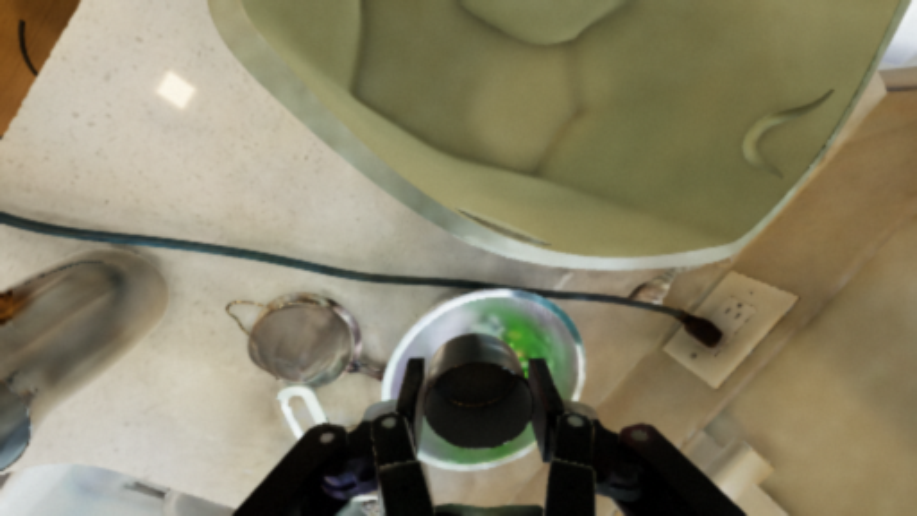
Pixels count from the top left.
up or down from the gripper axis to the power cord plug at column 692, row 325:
down
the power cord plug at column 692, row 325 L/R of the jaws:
right
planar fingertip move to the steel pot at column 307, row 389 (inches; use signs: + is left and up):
+4.6, -2.8
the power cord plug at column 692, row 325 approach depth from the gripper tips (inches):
8.9
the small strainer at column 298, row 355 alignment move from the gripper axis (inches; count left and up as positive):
+5.7, -3.0
